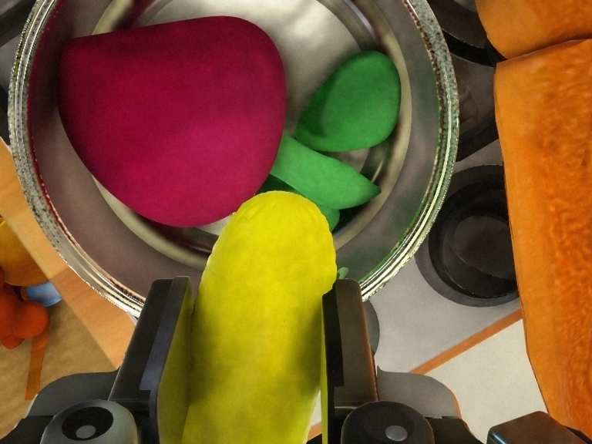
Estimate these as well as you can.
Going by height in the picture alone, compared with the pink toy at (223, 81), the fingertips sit lower.
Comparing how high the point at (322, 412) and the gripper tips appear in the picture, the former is lower.
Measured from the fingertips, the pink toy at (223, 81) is 4.1 inches away.
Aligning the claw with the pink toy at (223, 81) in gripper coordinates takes 0.6 inches to the left and 1.0 inches up.
